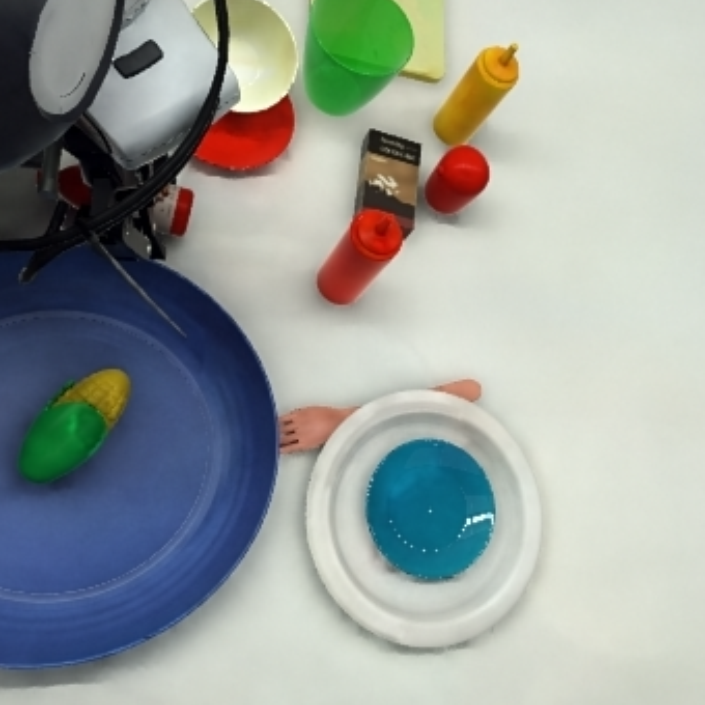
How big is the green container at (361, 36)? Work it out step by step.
Physical size ≈ 9.1 cm
Edge pixels: (304, 88), (392, 0)
Size in pixels = √((392 - 304)² + (88 - 0)²) = 124 px
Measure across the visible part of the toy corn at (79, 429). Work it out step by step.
Physical size ≈ 3.9 cm
Edge pixels: (50, 400), (97, 447)
Size in pixels = √((97 - 50)² + (447 - 400)²) = 66 px
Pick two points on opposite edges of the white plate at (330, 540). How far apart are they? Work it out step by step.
Physical size ≈ 17.5 cm
Edge pixels: (424, 390), (424, 646)
Size in pixels = 646 - 390 = 256 px
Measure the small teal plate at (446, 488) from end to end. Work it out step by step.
Physical size ≈ 9.6 cm
Edge pixels: (430, 440), (430, 577)
Size in pixels = 577 - 440 = 137 px
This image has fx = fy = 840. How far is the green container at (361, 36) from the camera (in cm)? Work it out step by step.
Depth = focal length × physical size / size in pixels = 840 × 9.1 / 124 = 61.6 cm
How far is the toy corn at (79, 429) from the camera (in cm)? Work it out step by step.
Depth = focal length × physical size / size in pixels = 840 × 3.9 / 66 = 49.6 cm
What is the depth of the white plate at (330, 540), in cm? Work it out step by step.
Depth = focal length × physical size / size in pixels = 840 × 17.5 / 256 = 57.4 cm
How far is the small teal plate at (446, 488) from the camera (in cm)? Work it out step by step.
Depth = focal length × physical size / size in pixels = 840 × 9.6 / 137 = 58.9 cm
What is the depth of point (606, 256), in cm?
73.4
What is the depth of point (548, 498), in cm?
64.5
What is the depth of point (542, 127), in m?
0.743
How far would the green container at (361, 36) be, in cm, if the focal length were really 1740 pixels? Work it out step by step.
Depth = focal length × physical size / size in pixels = 1740 × 9.1 / 124 = 127.7 cm
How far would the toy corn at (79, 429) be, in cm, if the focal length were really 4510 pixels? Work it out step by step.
Depth = focal length × physical size / size in pixels = 4510 × 3.9 / 66 = 266.5 cm
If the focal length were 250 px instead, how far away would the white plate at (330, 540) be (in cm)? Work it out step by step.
Depth = focal length × physical size / size in pixels = 250 × 17.5 / 256 = 17.1 cm
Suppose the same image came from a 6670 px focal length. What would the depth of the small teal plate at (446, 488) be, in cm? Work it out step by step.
Depth = focal length × physical size / size in pixels = 6670 × 9.6 / 137 = 467.4 cm
